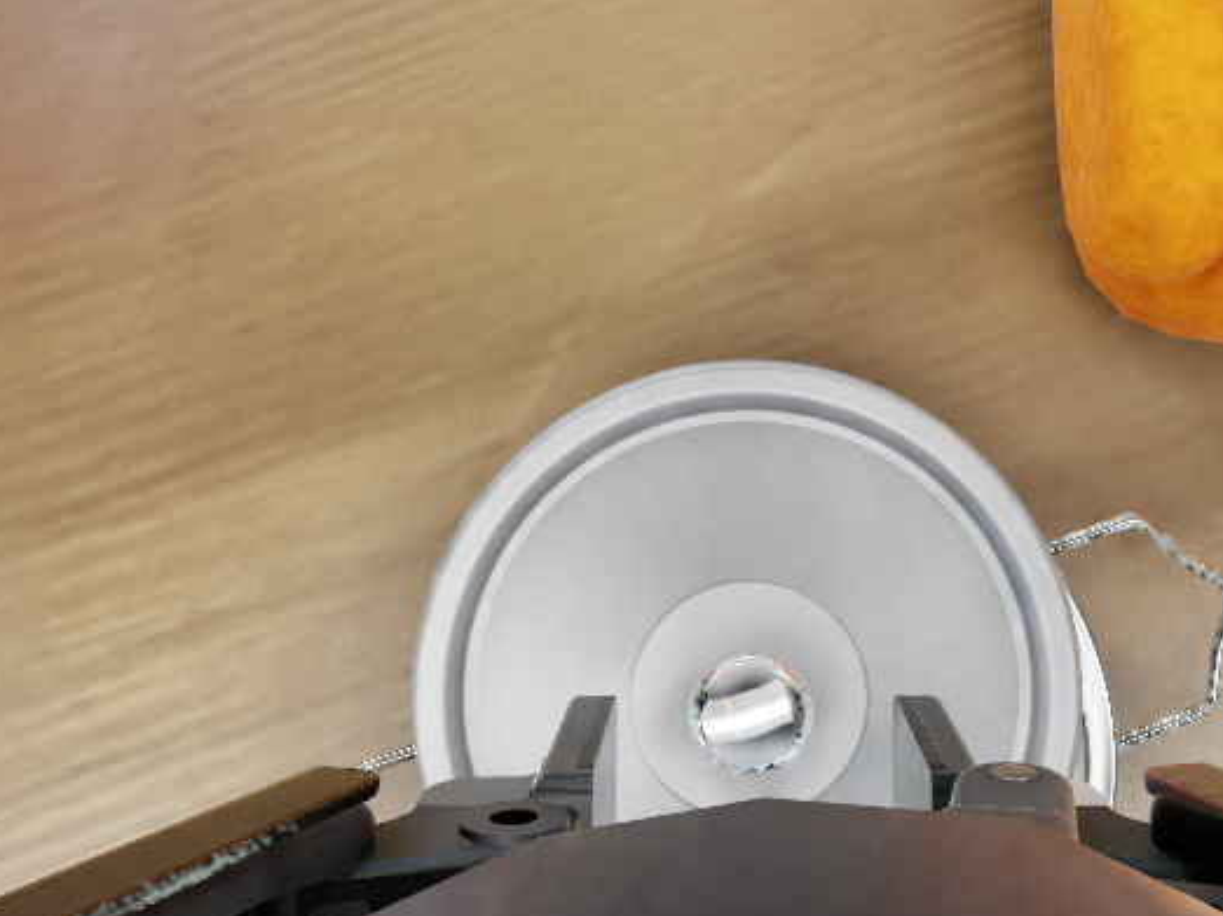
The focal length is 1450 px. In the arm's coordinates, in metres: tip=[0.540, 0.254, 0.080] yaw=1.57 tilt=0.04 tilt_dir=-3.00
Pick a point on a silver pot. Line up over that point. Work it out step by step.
Silver pot: pixel (1088, 762)
Going straight down, the gripper lands at: (754, 759)
Gap right in the picture ≈ 0.050 m
Gap up in the picture ≈ -0.004 m
Picture right, in the arm's axes = (cos(yaw), sin(yaw)) = (cos(1.57), sin(1.57)) = (0.001, 1.000)
Picture up, in the arm's axes = (-sin(yaw), cos(yaw)) = (-1.000, 0.001)
Move = gap right × picture right + gap up × picture up = 0.050 × (0.001, 1.000) + (-0.004) × (-1.000, 0.001) = (0.004, 0.050) m
Goal = tip + move = (0.540, 0.254) + (0.004, 0.050) = (0.544, 0.304) m
Distance to move = √(0.004² + 0.050²) = 0.050 m
Lined up to begin with (within 0.02 m)? 0.050 ≥ 0.02, so no
